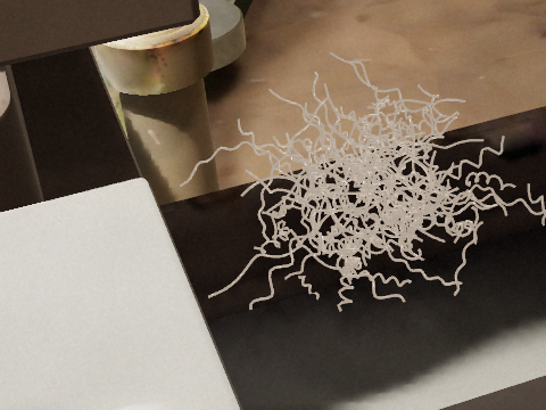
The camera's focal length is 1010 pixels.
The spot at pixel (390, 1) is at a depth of 2.0 m.
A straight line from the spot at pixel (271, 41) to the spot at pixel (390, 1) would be 0.3 m long.
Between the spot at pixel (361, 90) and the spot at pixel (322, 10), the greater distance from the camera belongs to the spot at pixel (322, 10).
